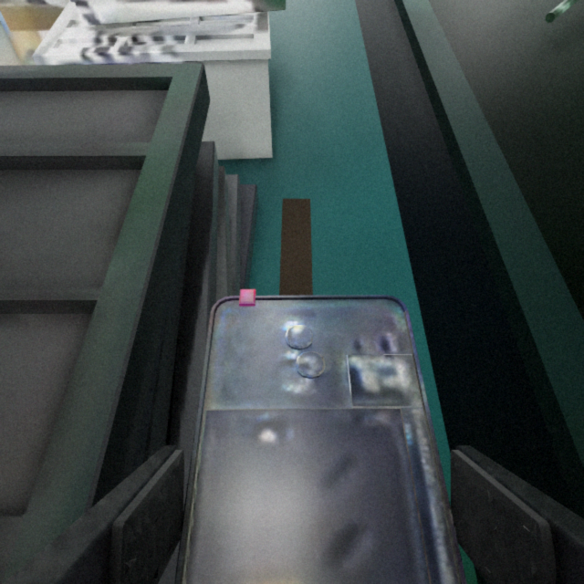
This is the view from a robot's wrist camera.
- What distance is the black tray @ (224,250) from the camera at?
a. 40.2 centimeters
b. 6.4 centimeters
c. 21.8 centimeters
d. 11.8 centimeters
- a
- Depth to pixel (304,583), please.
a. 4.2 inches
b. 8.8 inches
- a
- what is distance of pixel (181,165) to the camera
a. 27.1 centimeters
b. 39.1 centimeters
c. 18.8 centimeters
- a
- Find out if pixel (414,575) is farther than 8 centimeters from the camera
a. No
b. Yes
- b
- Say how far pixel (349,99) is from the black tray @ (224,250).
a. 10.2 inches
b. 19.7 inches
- b
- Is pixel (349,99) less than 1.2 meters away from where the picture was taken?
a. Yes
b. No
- a
